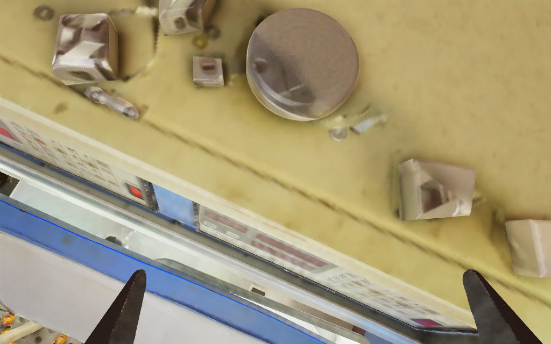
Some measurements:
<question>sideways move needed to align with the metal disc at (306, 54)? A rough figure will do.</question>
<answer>Maybe 0.01 m to the right.</answer>
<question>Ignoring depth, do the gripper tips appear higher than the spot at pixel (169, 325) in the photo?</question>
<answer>Yes.</answer>
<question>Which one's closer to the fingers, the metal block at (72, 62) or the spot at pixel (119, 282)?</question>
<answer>The metal block at (72, 62) is nearer.</answer>
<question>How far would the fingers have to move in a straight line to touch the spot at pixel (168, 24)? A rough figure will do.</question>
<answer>0.17 m.</answer>
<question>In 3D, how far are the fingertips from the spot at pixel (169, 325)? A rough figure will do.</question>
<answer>The fingertips are 0.25 m from the spot at pixel (169, 325).</answer>
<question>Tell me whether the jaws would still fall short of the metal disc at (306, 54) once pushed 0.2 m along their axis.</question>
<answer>No.</answer>
